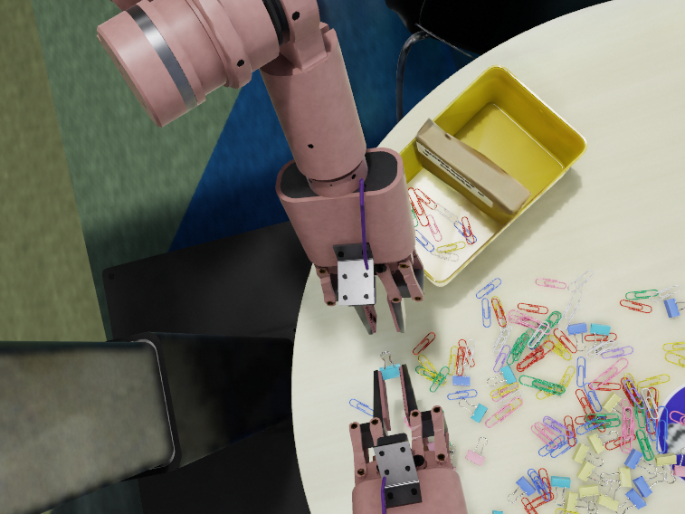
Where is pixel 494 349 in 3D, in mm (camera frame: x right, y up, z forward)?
(170, -104, 751)

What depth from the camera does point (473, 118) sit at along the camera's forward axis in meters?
0.791

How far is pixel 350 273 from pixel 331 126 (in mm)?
135

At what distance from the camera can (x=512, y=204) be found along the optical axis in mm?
666

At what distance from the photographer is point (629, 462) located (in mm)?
710

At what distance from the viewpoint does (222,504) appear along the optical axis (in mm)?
1207

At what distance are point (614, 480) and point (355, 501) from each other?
35.0 centimetres

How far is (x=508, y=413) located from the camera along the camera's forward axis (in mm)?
740

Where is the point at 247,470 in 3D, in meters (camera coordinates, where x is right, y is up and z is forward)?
(-0.175, -0.392, 1.207)

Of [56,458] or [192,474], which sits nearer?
[56,458]

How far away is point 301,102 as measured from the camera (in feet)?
1.258

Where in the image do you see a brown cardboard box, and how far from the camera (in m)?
(452,153), 0.676 m

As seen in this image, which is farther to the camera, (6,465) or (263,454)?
(263,454)

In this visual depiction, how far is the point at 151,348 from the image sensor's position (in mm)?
658

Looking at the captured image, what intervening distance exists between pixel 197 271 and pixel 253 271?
0.368 ft

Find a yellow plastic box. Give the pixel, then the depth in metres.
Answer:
(498, 97), 0.769 metres

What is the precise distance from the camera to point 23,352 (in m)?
0.458

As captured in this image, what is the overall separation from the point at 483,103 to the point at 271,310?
0.610 metres

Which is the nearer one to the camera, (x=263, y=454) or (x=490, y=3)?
(x=490, y=3)
